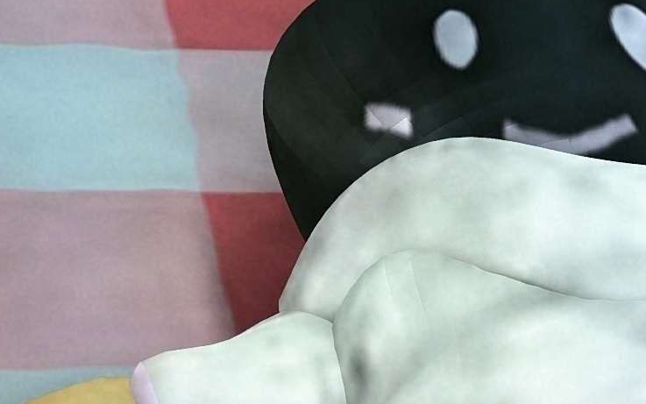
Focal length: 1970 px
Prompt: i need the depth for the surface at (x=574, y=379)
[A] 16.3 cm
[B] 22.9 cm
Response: [B] 22.9 cm

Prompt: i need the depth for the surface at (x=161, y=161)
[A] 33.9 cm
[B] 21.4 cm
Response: [A] 33.9 cm

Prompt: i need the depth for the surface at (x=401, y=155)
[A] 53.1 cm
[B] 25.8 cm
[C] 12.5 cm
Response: [B] 25.8 cm

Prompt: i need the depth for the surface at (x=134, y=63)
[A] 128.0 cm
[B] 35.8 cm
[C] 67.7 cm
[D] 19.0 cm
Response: [B] 35.8 cm

